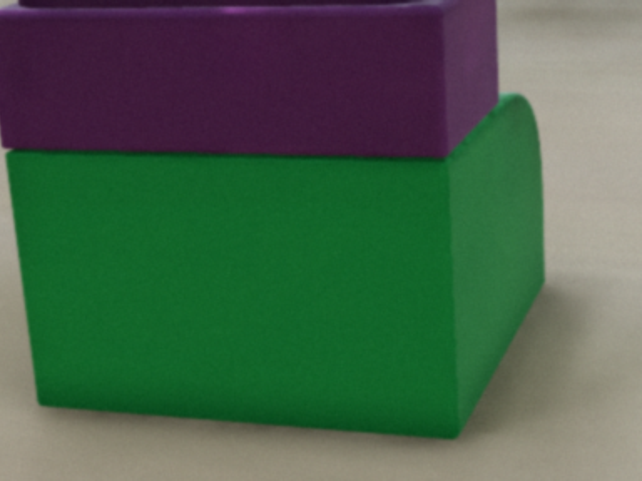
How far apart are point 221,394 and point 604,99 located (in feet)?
0.681

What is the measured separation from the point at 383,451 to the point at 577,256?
83 mm

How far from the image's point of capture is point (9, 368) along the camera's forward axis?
227 millimetres

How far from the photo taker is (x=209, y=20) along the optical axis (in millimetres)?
185

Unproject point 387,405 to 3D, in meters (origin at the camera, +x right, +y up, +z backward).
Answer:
(0.009, -0.022, -0.194)

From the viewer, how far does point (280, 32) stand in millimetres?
182

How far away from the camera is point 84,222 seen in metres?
0.200

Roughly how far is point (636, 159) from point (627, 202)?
34mm

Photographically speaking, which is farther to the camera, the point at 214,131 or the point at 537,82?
the point at 537,82

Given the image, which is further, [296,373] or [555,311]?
[555,311]

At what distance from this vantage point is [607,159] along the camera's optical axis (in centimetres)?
32.3

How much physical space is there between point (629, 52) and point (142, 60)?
27.7cm

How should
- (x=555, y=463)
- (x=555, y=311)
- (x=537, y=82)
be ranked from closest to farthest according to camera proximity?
(x=555, y=463) → (x=555, y=311) → (x=537, y=82)

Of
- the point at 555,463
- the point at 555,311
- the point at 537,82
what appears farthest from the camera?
the point at 537,82

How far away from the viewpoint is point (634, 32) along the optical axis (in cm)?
47.1

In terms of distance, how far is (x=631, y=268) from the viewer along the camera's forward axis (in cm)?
25.3

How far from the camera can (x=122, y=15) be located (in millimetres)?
189

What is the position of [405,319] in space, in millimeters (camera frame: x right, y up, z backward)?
(11, -10, -189)

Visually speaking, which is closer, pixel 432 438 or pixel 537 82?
pixel 432 438

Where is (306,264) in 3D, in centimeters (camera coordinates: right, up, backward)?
(-0.2, -0.3, -19.1)

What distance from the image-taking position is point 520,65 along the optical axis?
0.431 m

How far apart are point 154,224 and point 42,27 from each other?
1.16 inches
